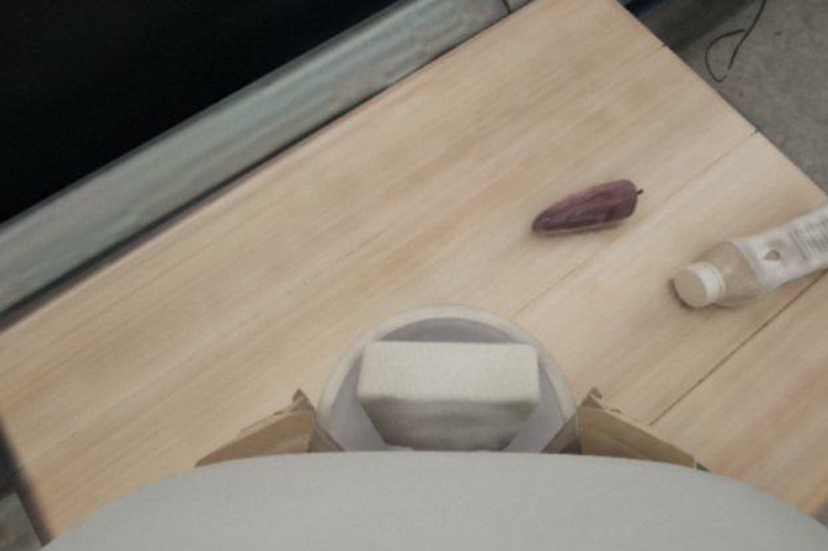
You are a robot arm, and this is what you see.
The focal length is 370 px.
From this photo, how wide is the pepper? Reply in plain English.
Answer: The physical width of the pepper comes out to 1.5 inches.
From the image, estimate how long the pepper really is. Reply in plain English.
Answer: Physically, the pepper is about 4.0 inches in length.
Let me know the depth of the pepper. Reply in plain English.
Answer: From where the picture was taken, the pepper is about 14.1 inches away.
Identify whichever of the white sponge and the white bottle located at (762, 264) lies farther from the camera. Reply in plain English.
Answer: Between the white sponge and the white bottle located at (762, 264), the one lying at greater depth is the white bottle.
